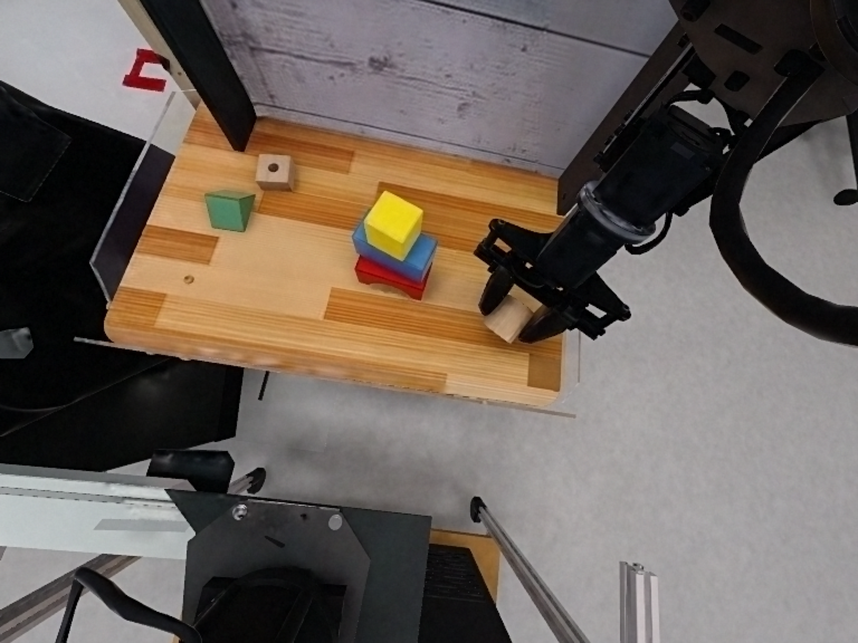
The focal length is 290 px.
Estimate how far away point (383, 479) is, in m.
0.722
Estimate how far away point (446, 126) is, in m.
0.283
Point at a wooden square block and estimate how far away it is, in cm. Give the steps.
Location: (276, 175)
Edge pixels: (274, 190), (276, 155)
Span in pixels = sqrt((276 - 274)^2 + (190 - 155)^2) = 35 px
True span ≈ 3.3 cm
Depth = focal length * true span / span in pixels = 290 * 3.3 / 35 = 27.3 cm
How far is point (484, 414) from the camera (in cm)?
78.3
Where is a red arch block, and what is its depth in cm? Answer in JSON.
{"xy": [377, 275], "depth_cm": 24.3}
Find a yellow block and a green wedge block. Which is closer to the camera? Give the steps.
Yellow block: pixel (392, 232), depth ≈ 18.9 cm
Green wedge block: pixel (225, 213), depth ≈ 26.2 cm
Depths: 18.9 < 26.2
Closer: yellow block
